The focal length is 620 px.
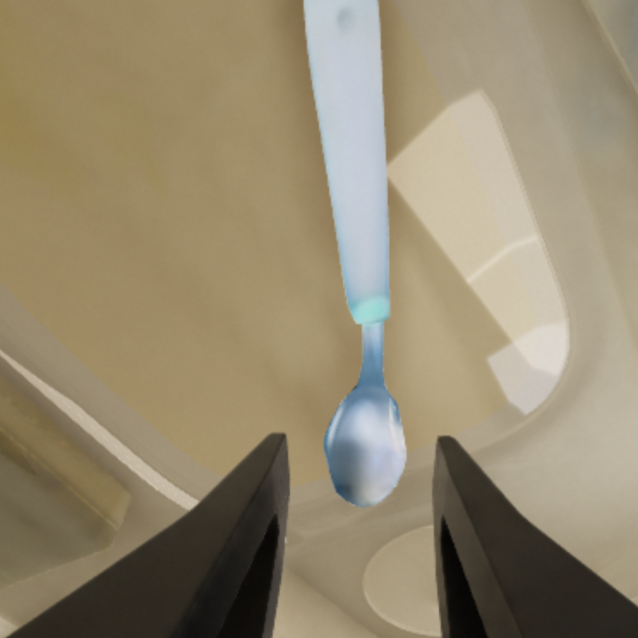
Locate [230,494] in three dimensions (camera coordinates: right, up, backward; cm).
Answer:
(-1.2, -2.5, -8.7)

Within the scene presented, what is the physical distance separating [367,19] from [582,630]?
11.0cm

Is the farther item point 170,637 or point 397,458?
point 397,458

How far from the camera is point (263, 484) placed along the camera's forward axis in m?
0.092

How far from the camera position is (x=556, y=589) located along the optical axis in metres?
0.061

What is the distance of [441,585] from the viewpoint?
0.330 feet

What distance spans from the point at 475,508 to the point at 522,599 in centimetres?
2.1

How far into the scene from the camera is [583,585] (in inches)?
2.41

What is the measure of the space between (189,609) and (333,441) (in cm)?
11.9

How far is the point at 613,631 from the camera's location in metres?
0.054

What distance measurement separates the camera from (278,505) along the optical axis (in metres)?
0.106

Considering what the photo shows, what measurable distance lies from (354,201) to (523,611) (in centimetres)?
9.7

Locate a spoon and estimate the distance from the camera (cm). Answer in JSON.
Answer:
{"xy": [367, 424], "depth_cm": 18.2}

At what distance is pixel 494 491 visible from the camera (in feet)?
0.281

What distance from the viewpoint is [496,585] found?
0.064 metres

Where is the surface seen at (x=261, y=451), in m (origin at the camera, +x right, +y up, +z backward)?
(-0.009, -0.022, -0.103)
